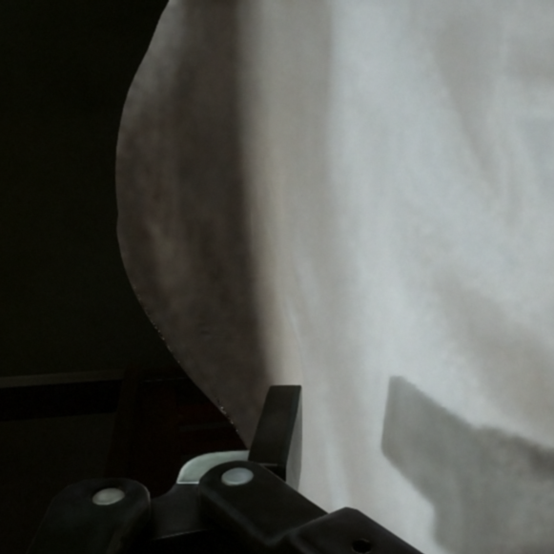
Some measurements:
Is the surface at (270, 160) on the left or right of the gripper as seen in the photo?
Left, judging by the image.
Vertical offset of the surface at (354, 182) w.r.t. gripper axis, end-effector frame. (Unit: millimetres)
48 mm up relative to the gripper axis.
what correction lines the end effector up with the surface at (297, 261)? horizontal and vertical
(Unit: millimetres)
It needs 47 mm to the left and 19 mm up.
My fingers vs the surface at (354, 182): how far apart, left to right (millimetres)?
From here, 30 mm to the left.
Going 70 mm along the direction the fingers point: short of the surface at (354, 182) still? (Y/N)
N
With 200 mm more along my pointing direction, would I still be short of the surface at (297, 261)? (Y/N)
N
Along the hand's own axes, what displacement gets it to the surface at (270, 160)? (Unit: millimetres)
In the end effector's frame, the offset from the fingertips to the surface at (270, 160) is 57 mm to the left, 48 mm up and 87 mm forward.
